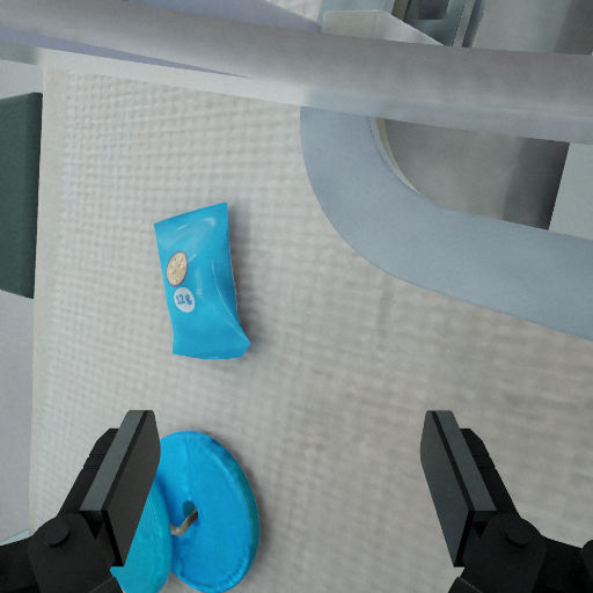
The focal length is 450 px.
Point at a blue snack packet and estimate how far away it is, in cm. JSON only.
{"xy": [199, 319], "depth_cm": 28.6}
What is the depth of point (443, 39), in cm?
6.5
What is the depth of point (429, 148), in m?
0.109
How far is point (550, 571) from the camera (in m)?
0.097
